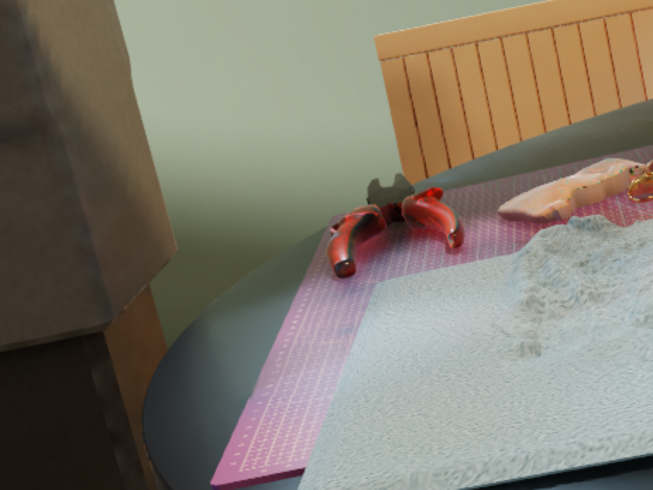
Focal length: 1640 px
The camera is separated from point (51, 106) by 0.897 meters.
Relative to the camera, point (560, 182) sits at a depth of 0.931 meters.
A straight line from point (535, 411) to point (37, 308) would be 0.394 meters long.
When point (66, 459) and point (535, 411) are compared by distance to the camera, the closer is point (535, 411).
